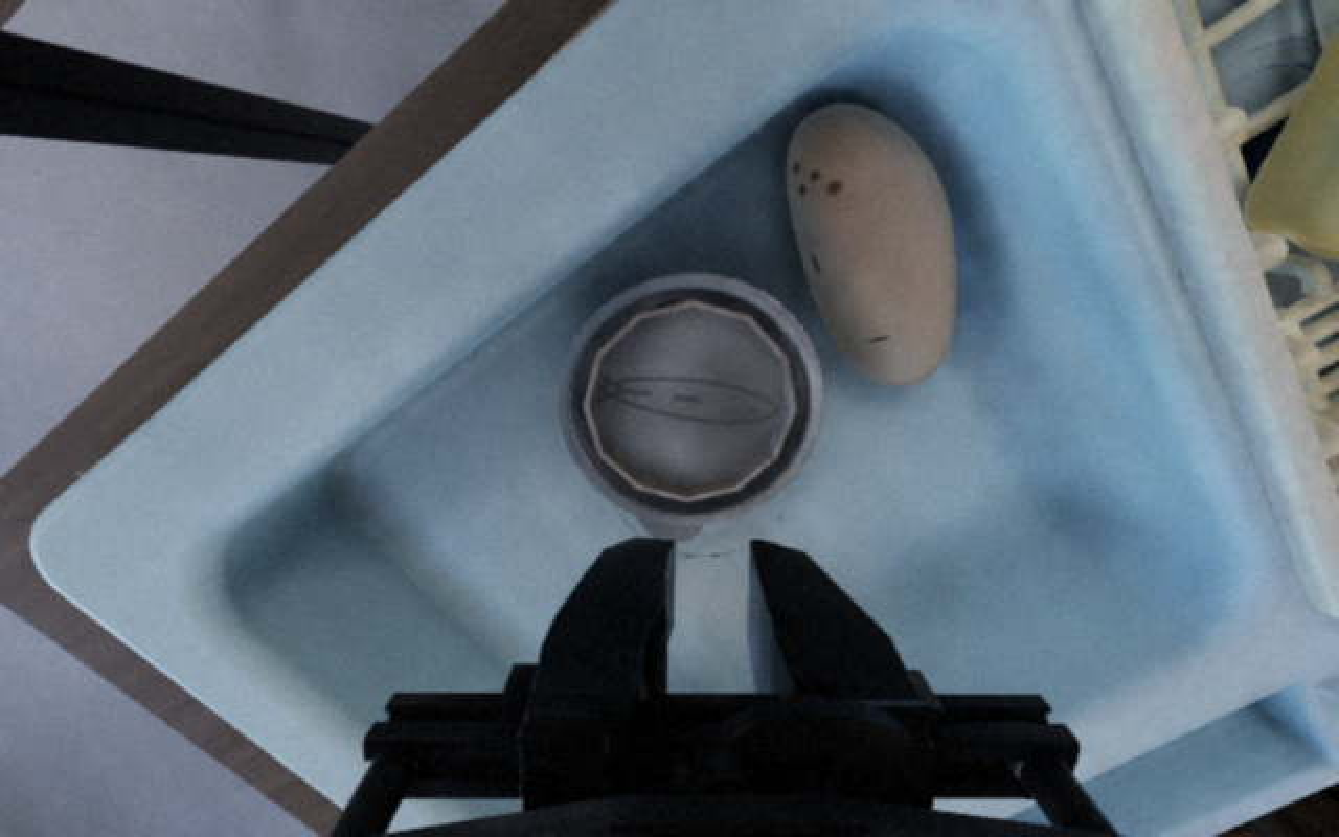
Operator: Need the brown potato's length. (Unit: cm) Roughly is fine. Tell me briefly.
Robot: About 7 cm.
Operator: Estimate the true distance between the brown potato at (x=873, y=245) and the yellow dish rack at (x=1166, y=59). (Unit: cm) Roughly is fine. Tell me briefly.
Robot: roughly 5 cm
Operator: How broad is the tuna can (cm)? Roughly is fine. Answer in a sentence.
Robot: That'd be about 5 cm.
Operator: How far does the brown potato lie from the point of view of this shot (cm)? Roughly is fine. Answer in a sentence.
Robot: I'd estimate 13 cm.
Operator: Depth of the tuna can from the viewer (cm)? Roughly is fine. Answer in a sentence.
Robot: I'd estimate 15 cm.
